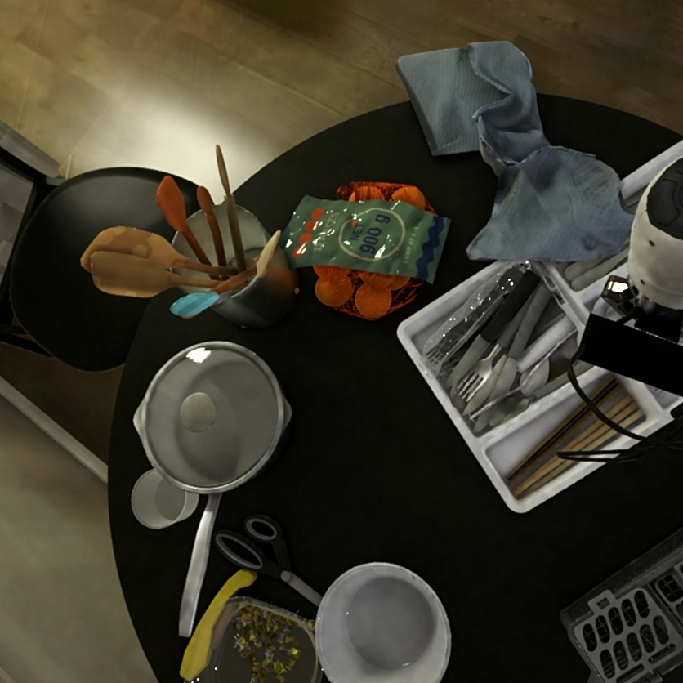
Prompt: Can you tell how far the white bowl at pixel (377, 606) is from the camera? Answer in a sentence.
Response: The camera is separated from the white bowl at pixel (377, 606) by 83.4 cm.

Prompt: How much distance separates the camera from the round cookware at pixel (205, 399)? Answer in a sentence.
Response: The round cookware at pixel (205, 399) lies at roughly 80.8 cm from the camera.

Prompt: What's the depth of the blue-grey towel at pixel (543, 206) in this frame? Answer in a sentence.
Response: The blue-grey towel at pixel (543, 206) lies at roughly 83.3 cm from the camera.

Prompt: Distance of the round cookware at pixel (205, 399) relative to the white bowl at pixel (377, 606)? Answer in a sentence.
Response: Going straight from the white bowl at pixel (377, 606) to the round cookware at pixel (205, 399) covers 35.1 cm.

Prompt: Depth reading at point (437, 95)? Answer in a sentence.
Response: By my estimate, point (437, 95) is 96.5 cm from the camera.

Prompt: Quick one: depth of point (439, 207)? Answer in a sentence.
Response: Measured from the camera, point (439, 207) is 93.2 cm away.

